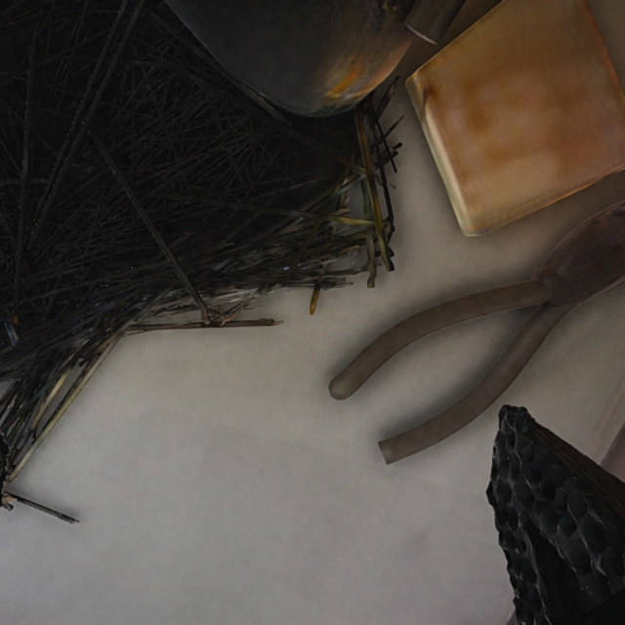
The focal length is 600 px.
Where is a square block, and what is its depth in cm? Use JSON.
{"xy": [490, 129], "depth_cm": 21.5}
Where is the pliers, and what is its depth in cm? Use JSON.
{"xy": [563, 279], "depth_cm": 22.6}
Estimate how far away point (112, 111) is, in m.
0.22
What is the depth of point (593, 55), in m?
0.21
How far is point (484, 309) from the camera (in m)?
0.23
